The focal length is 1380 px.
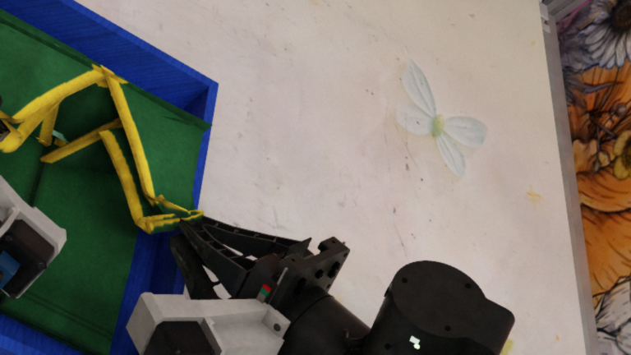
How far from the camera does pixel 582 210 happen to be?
1.433m

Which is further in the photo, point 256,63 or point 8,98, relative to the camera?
point 256,63

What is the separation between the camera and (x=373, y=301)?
43.45 inches

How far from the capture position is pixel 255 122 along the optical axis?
1.112m

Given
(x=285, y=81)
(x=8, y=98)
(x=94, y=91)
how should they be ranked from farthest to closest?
(x=285, y=81) > (x=94, y=91) > (x=8, y=98)

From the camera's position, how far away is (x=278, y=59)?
1.167 metres

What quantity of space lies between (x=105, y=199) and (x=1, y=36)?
0.498 feet

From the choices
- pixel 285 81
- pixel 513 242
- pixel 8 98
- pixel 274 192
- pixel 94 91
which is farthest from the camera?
pixel 513 242

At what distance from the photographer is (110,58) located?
1.023m

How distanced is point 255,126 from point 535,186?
341mm

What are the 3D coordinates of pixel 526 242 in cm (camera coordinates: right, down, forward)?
(19.5, 6.0, 127.3)

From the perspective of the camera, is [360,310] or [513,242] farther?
[513,242]

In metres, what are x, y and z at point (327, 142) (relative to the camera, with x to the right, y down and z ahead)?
(0.010, -0.029, 1.158)

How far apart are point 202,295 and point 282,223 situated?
0.227 m

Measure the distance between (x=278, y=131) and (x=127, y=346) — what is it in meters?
0.269

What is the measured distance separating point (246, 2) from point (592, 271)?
0.470 meters

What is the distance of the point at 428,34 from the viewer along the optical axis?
132.8 centimetres

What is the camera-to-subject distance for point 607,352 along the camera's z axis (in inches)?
52.48

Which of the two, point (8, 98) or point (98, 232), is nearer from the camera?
point (8, 98)

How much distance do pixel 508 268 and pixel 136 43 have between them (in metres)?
0.421

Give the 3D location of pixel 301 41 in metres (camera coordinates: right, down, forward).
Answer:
(-0.012, -0.118, 1.198)

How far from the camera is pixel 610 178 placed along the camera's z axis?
55.79 inches

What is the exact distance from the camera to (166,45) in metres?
1.087
